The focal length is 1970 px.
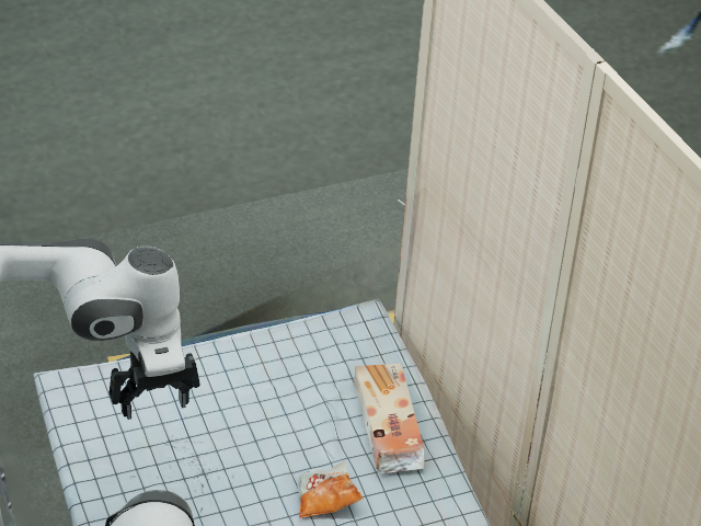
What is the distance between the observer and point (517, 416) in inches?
141.34

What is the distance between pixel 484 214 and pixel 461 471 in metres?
0.495

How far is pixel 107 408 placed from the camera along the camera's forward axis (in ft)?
12.107

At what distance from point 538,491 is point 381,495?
0.291 m

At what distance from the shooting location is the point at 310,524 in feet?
11.510

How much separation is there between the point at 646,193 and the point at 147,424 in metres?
1.161

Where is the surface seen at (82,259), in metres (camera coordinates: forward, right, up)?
(3.094, -0.420, 0.006)

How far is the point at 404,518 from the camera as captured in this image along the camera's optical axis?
352.5 centimetres

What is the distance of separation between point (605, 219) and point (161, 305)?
707 millimetres

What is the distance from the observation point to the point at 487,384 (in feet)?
11.985

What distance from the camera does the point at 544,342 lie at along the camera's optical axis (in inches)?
133.43

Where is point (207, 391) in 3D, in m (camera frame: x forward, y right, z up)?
(3.731, -0.270, -0.243)

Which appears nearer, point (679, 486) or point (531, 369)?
point (679, 486)

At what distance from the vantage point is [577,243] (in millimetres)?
3189

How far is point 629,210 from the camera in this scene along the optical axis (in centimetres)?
301.2

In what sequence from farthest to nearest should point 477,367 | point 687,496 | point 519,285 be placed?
point 477,367 > point 519,285 > point 687,496

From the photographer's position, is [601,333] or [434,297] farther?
[434,297]

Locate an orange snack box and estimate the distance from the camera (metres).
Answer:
(395, 411), 3.644 metres
